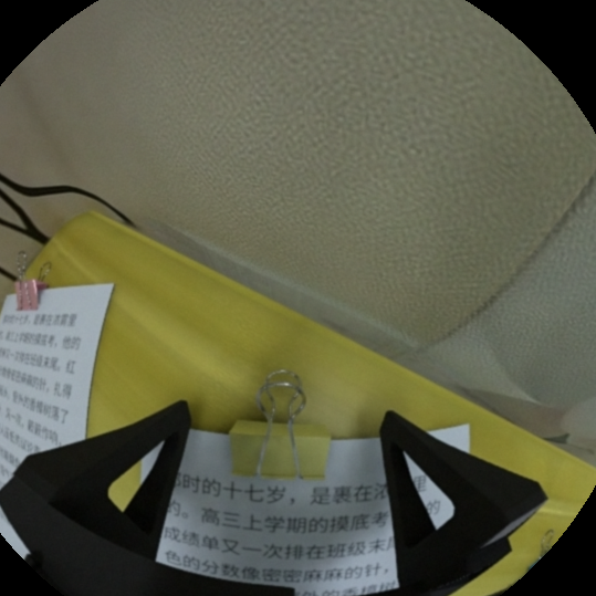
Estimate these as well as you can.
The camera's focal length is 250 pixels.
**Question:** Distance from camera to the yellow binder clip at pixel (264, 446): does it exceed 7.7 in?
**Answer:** Nope.

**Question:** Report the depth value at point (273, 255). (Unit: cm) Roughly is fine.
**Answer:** 13

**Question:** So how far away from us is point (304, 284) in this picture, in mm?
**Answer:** 137

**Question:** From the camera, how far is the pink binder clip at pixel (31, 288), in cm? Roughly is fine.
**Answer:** 14

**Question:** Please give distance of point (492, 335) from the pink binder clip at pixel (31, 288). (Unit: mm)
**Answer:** 353

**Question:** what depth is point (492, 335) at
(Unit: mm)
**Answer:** 88

